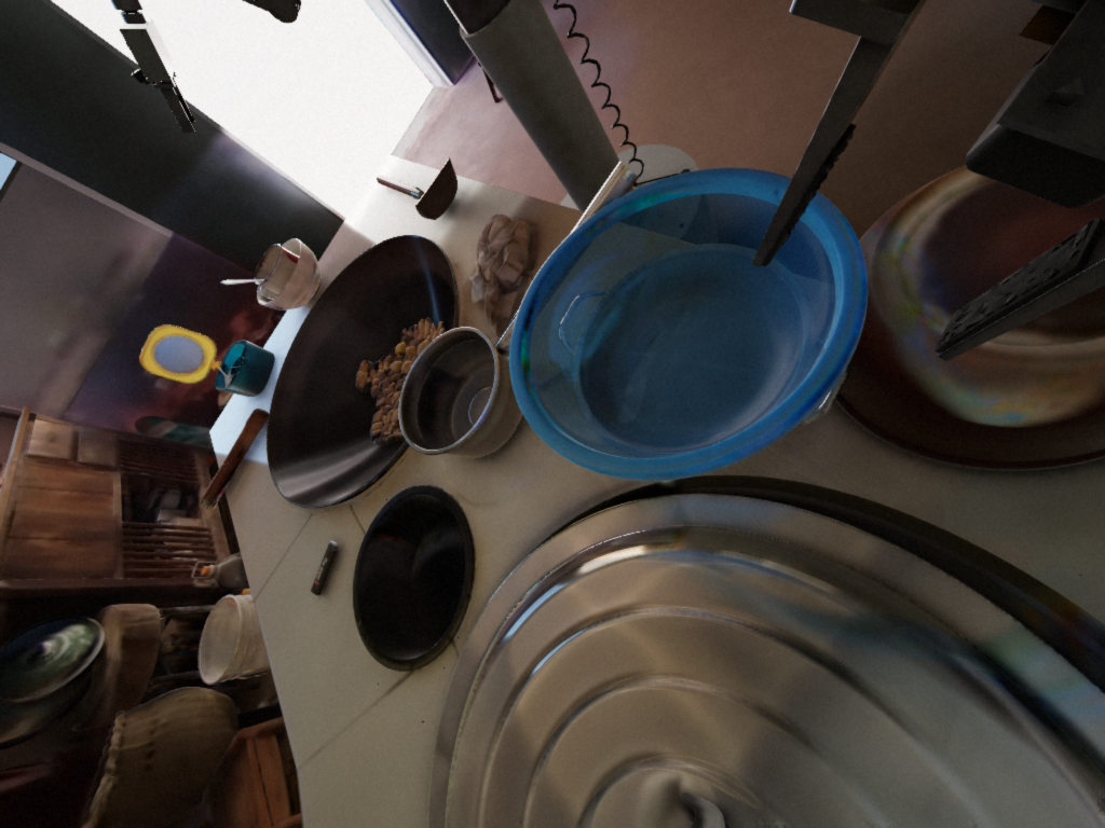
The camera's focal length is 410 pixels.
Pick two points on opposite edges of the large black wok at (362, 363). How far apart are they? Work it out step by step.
Actual size ≈ 57.7 cm
Opposite edges: (304, 507), (415, 235)
Apparent size = √((415 - 304)² + (507 - 235)²) = 294 px
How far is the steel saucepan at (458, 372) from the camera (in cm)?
55.0
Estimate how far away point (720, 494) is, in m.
0.399
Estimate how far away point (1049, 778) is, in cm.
23.2
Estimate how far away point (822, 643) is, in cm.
29.2
